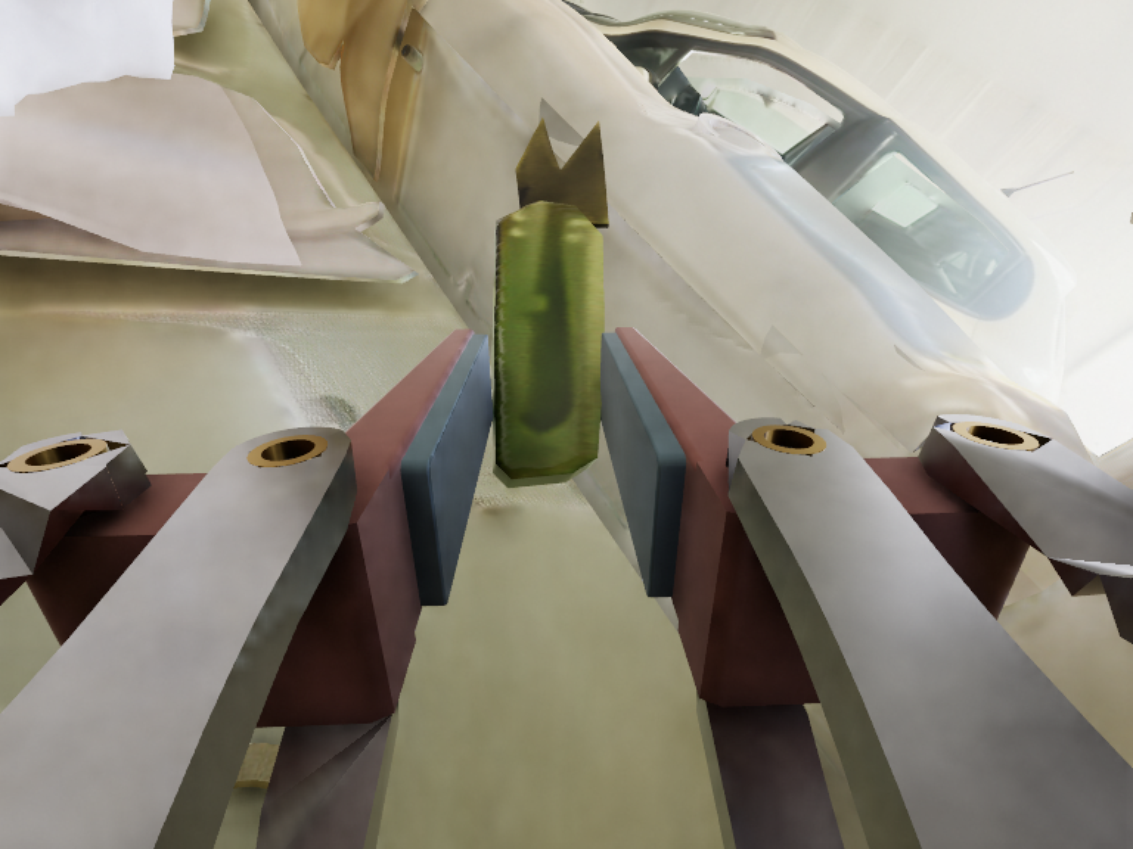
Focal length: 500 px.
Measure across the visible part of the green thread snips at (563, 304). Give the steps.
Real span ~ 2.6 cm
Opposite edges: (492, 301), (604, 306)
Apparent span = sqrt((604 - 492)**2 + (306 - 301)**2) = 112 px
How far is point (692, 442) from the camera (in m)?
0.06
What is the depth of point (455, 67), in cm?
34.7
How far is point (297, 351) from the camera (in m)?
0.25
